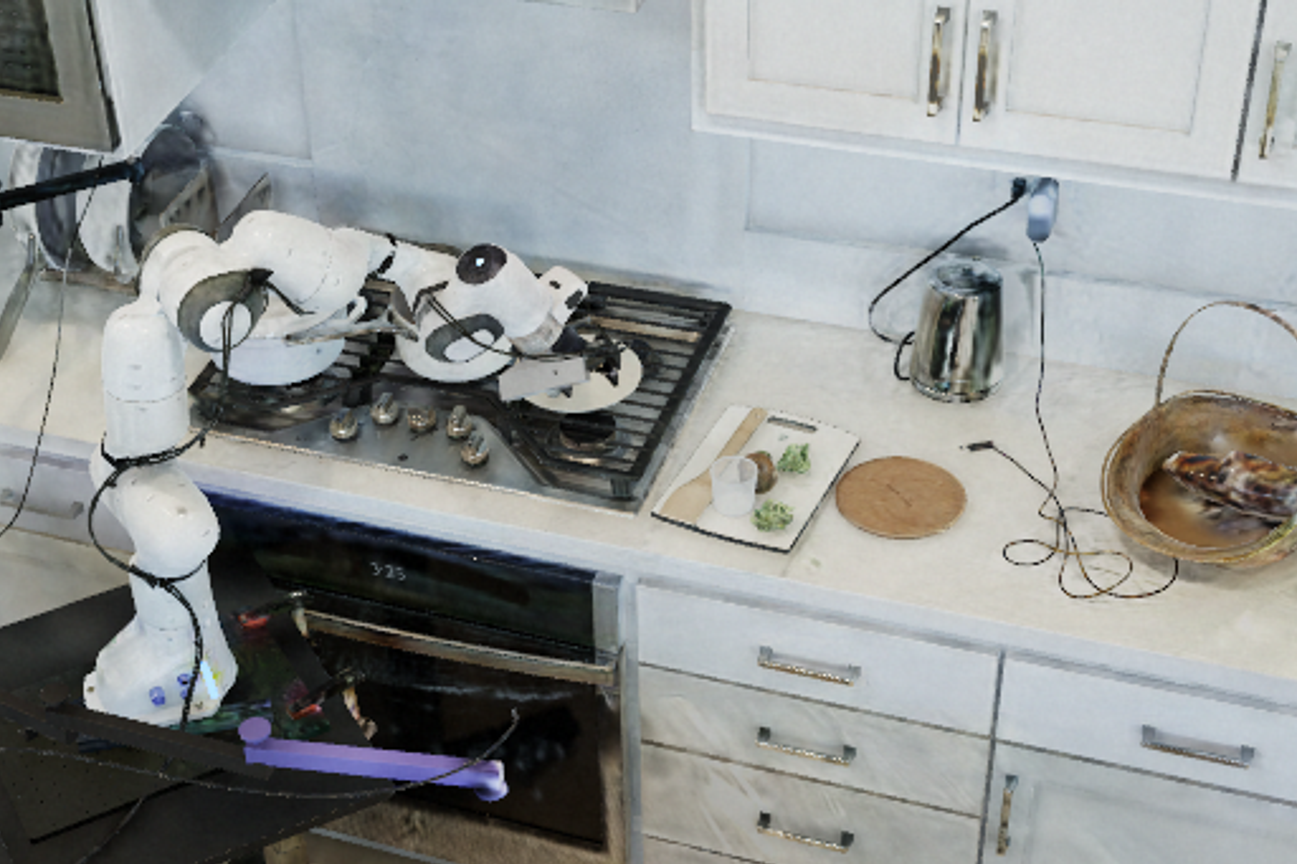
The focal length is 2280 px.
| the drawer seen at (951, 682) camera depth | 3.23 meters. |
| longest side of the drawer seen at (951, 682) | 0.52 meters. |
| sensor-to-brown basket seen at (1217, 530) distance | 3.20 meters. |
